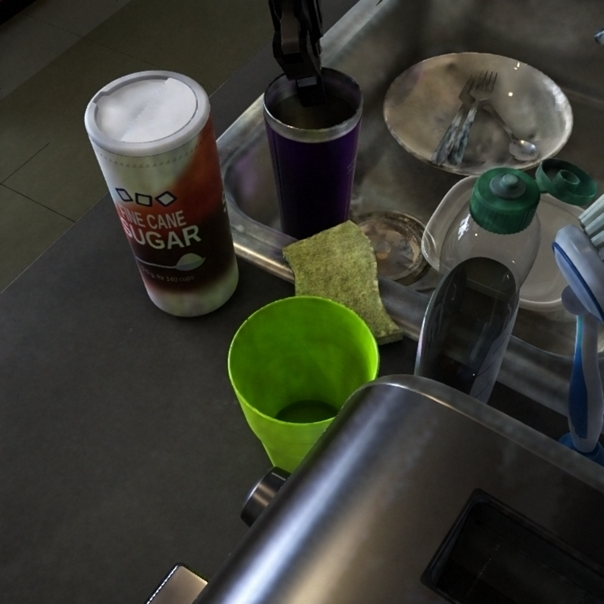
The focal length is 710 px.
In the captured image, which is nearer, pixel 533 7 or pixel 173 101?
pixel 173 101

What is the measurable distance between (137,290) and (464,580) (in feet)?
1.17

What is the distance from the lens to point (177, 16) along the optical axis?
2.31 m

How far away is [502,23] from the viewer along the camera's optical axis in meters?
0.89

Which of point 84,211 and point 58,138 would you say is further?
point 58,138

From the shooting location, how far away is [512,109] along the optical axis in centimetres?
87.4

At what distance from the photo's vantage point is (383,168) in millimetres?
835

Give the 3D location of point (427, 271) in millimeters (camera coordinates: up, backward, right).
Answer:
(32, -749, 132)

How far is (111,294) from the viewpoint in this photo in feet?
1.92

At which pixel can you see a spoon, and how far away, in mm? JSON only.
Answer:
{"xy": [521, 151], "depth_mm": 815}

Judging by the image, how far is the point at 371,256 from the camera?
1.866 ft

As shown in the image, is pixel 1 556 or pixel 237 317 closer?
pixel 1 556

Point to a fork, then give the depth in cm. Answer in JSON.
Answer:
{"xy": [449, 138], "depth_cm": 80.1}

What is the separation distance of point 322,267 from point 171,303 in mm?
122

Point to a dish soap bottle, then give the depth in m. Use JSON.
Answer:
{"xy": [477, 263], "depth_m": 0.342}

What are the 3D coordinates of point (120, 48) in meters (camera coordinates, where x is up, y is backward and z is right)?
(0.791, -2.219, -0.565)

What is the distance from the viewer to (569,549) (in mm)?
247

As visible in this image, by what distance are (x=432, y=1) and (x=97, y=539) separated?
739 mm

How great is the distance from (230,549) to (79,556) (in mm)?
98

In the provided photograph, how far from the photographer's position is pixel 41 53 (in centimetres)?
221.9
